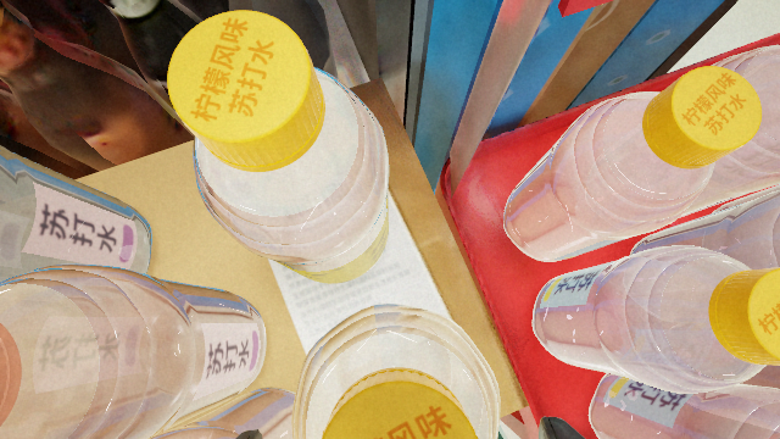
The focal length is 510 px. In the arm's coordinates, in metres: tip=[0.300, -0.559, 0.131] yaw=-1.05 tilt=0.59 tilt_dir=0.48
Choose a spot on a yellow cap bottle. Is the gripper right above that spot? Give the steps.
Yellow cap bottle: at (573, 207)
Going straight down, the gripper lands at: (395, 418)
Offset right in the image ≈ 0.085 m
Offset up in the image ≈ 0.070 m
Image right, in the arm's axes = (cos(yaw), sin(yaw)) = (cos(-1.05), sin(-1.05)) = (0.498, -0.867)
Image up, in the arm's axes = (-sin(yaw), cos(yaw)) = (0.867, 0.498)
Move = offset right × image right + offset up × image up = 0.085 × (0.498, -0.867) + 0.070 × (0.867, 0.498) = (0.103, -0.039) m
Goal = tip + move = (0.300, -0.559) + (0.103, -0.039) = (0.403, -0.598) m
Length of the move = √(0.103² + (-0.039)²) = 0.110 m
Lined up (within 0.02 m)? 0.110 ≥ 0.02, so no
